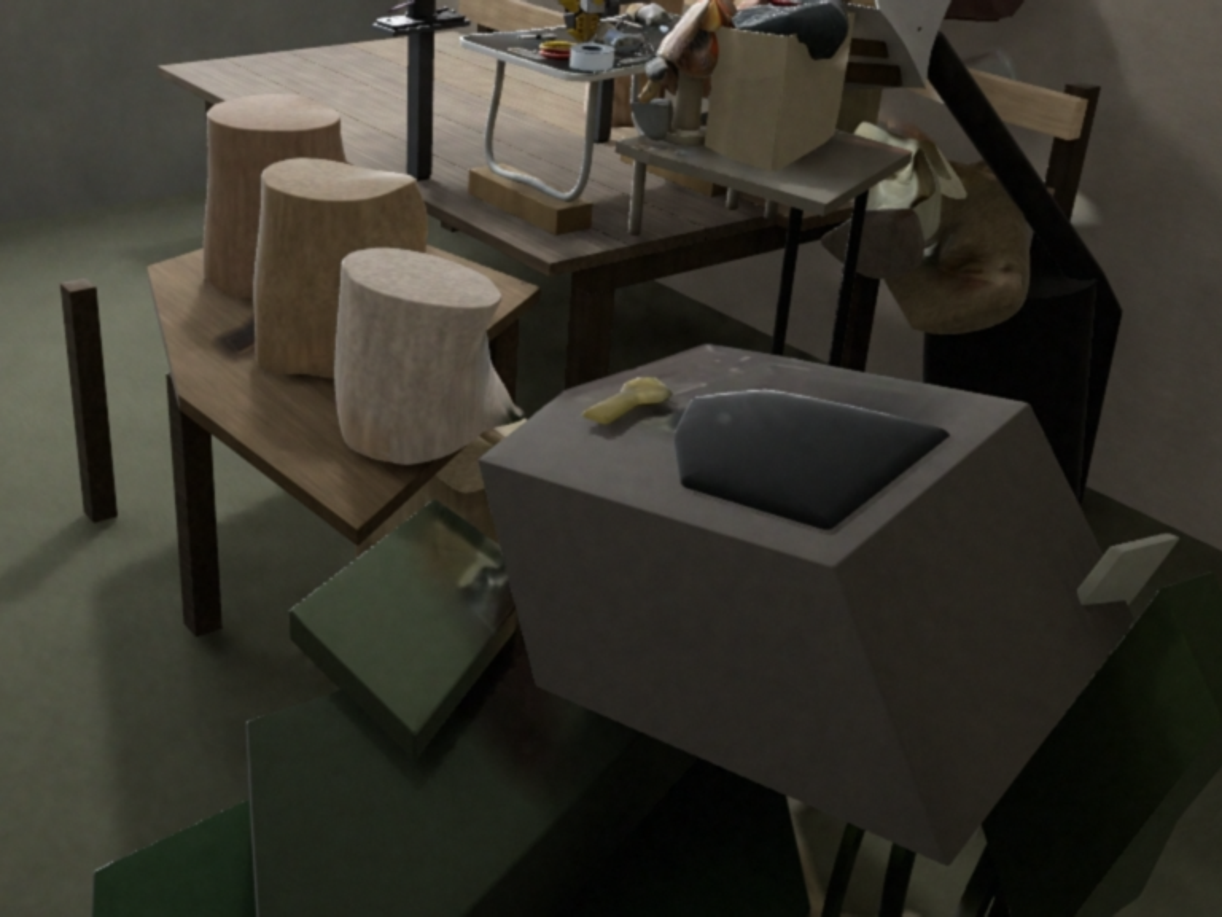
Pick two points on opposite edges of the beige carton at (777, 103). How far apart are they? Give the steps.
Actual size ≈ 29.9 cm
Edge pixels: (771, 171), (786, 6)
Size in pixels = √((786 - 771)² + (171 - 6)²) = 166 px
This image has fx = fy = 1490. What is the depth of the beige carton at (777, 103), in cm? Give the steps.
Depth = focal length × actual size / size in pixels = 1490 × 29.9 / 166 = 268.4 cm
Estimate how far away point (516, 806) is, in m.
1.665
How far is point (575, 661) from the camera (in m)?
1.699
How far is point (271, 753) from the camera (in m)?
1.733
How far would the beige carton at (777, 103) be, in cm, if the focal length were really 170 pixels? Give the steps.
Depth = focal length × actual size / size in pixels = 170 × 29.9 / 166 = 30.6 cm
